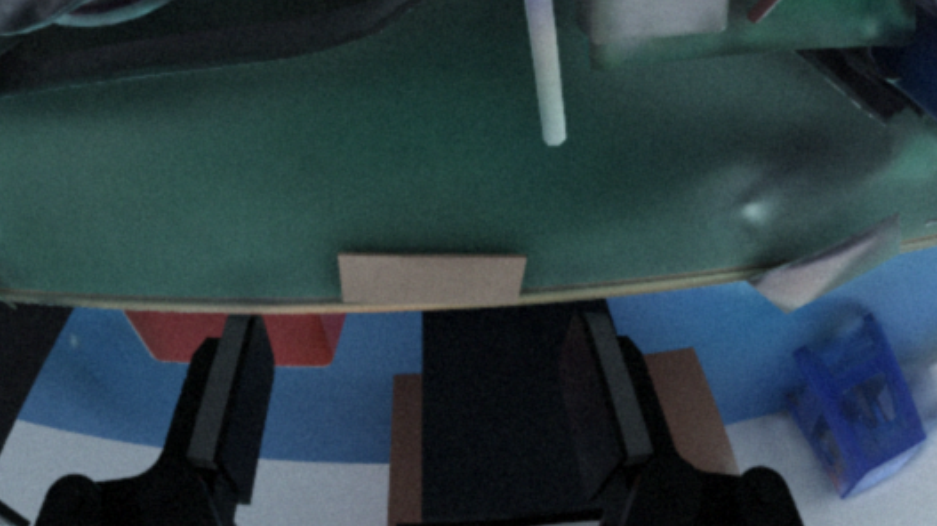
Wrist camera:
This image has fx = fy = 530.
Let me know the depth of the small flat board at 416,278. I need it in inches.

~5.1 inches

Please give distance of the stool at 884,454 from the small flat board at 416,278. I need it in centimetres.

~184.0 centimetres

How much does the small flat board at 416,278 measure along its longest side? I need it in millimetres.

~46 millimetres

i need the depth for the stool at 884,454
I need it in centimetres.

~95.7 centimetres

